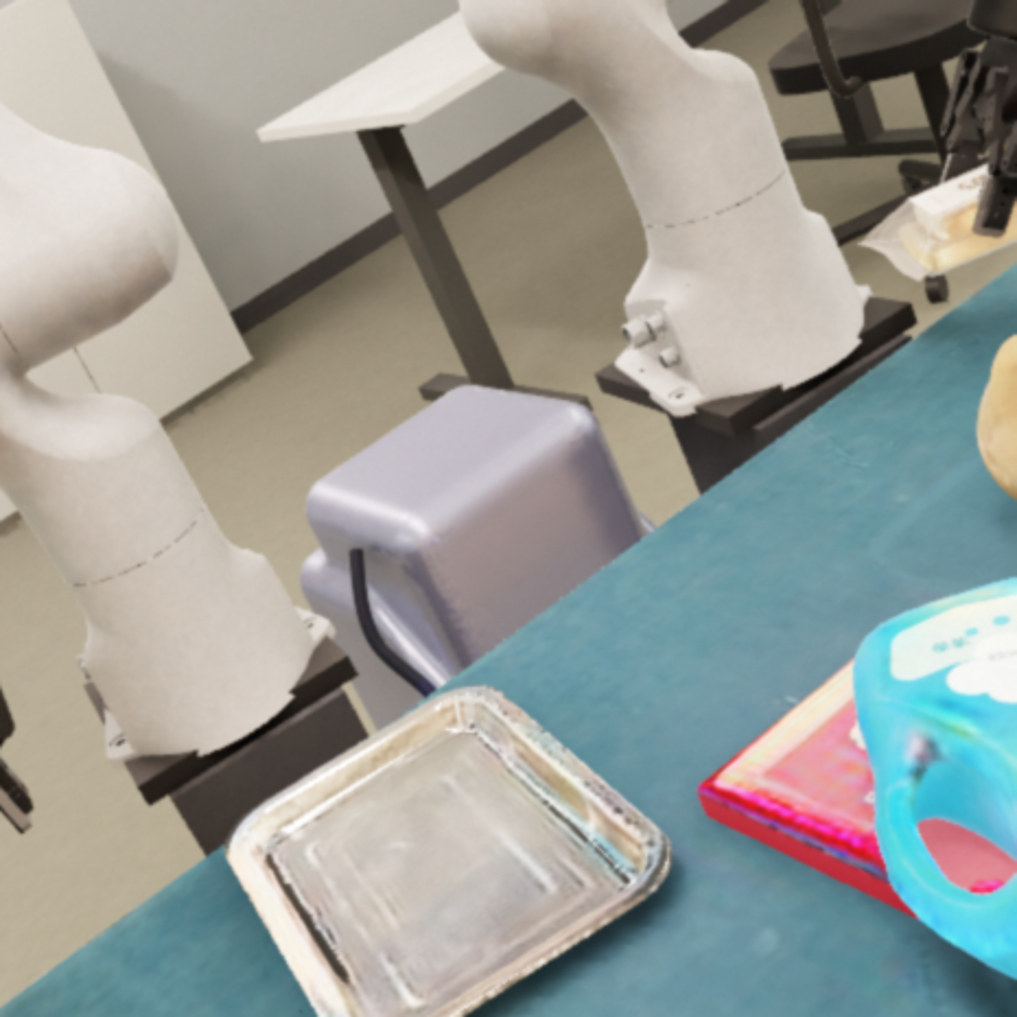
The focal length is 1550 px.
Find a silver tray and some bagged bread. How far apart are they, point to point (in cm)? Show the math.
Silver tray: pixel (418, 928), depth ≈ 81.4 cm
Bagged bread: pixel (952, 241), depth ≈ 101.3 cm
Offset across the image ≈ 53.6 cm
Depth offset = 101.3 - 81.4 = 19.9 cm
Straight-line distance = √(offset across the image² + depth offset²) = √(53.6² + 19.9²) = 57.2 cm
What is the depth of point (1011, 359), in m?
0.82
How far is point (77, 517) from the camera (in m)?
1.01
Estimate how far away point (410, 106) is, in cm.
289.1
